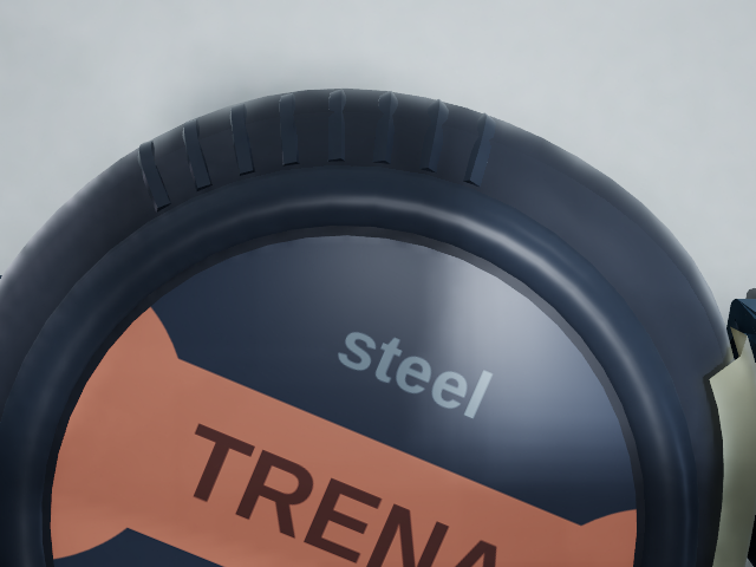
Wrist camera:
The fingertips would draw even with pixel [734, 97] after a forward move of 4.3cm.
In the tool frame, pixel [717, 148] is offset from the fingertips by 5.1cm right, 1.9cm up and 4.1cm forward.
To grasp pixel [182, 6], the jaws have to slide left.
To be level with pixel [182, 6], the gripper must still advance 4.5cm.
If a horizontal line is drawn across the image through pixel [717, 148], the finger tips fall below it.
